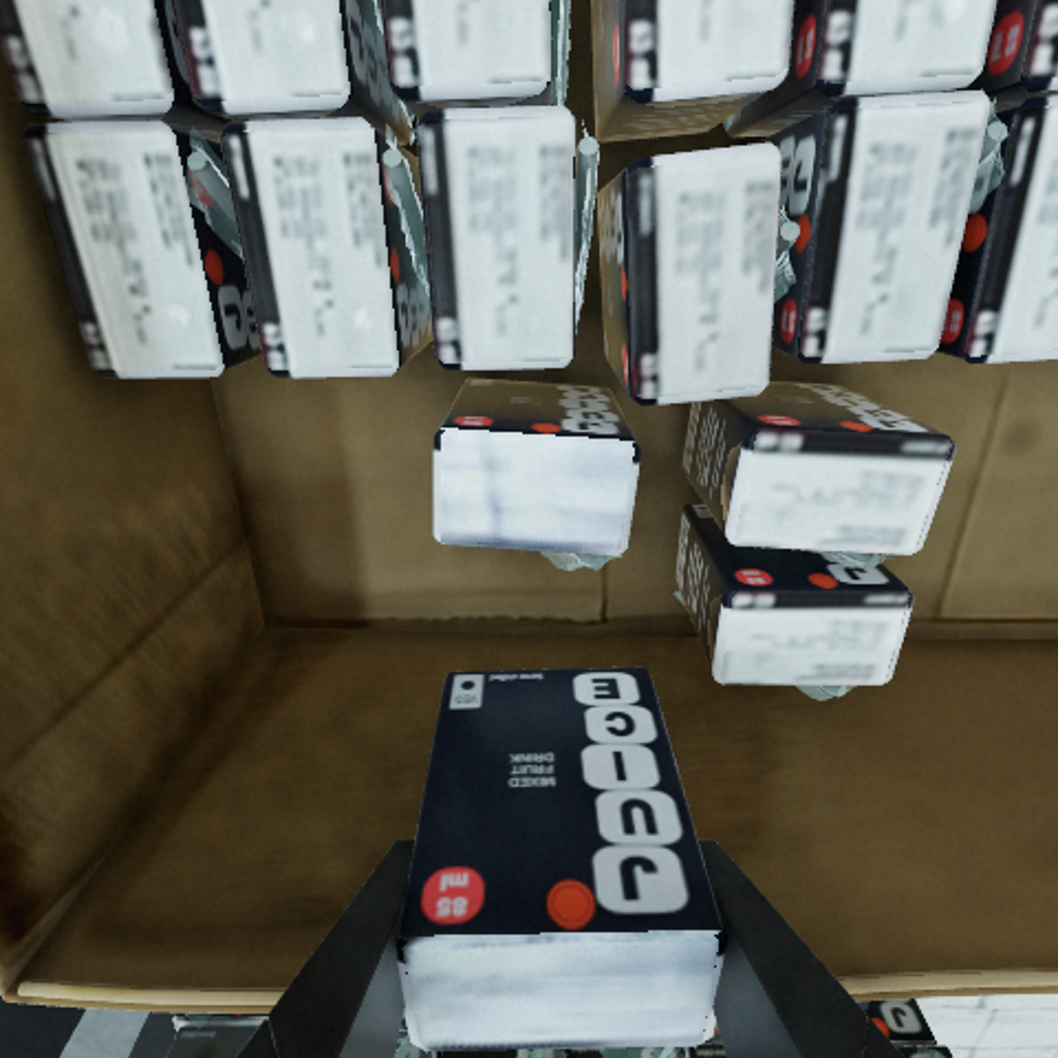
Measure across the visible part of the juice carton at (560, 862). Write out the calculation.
True size ≈ 4.7 cm
Endpoints: (410, 862), (705, 862)
Size in pixels = 705 - 410 = 295 px
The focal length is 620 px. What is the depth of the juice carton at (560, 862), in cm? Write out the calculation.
Distance from the camera = focal length * true size / size in pixels = 620 * 4.7 / 295 = 9.9 cm
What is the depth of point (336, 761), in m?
0.182
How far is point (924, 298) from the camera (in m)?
0.132
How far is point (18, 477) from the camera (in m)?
0.125
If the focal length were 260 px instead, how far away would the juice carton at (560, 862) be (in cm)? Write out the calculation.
Distance from the camera = focal length * true size / size in pixels = 260 * 4.7 / 295 = 4.1 cm
